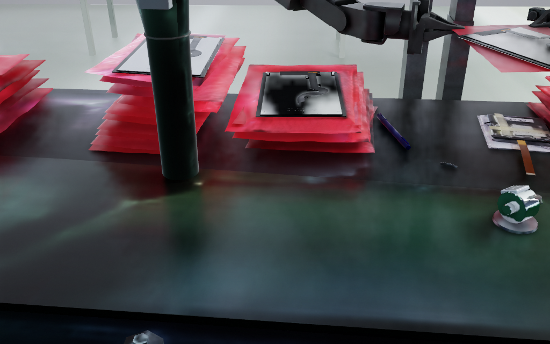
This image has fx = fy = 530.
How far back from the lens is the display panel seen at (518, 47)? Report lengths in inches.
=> Around 35.0 inches.
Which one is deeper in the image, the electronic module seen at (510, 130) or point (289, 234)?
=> The electronic module seen at (510, 130).
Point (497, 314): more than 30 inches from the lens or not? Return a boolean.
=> False
